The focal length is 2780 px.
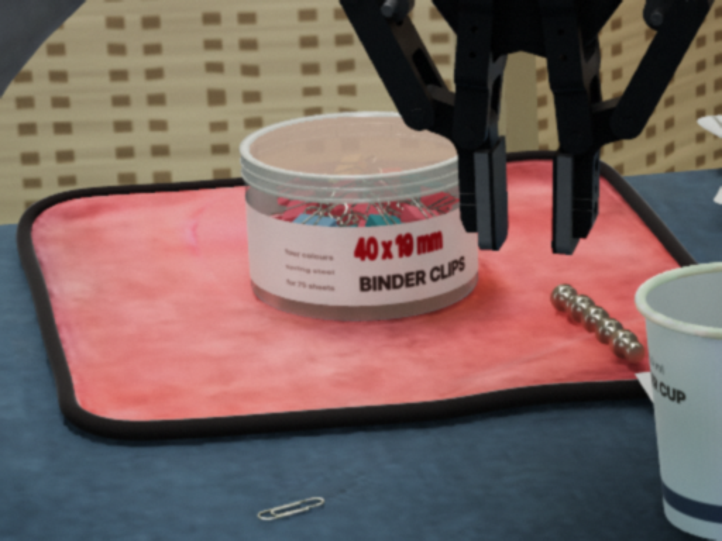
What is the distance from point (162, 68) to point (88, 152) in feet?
0.27

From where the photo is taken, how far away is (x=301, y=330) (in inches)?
47.33

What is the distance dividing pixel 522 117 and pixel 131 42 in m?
0.28

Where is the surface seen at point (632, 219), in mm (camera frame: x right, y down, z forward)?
(131, -25, 1340)

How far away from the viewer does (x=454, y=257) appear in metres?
1.22

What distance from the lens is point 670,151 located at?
214.4 centimetres

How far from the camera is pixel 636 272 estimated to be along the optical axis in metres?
1.26

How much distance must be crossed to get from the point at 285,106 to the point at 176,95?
0.08 meters

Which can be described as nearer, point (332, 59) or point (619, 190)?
point (619, 190)

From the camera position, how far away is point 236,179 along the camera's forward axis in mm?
1393

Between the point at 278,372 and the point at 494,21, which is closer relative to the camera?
the point at 494,21

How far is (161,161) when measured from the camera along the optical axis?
1.97m

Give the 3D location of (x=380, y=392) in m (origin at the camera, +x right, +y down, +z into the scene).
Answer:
(0.008, 0.050, 1.130)

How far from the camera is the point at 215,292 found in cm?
125.4

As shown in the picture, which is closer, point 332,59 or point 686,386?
point 686,386

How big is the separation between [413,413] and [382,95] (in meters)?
0.88

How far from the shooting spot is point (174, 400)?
3.700 ft
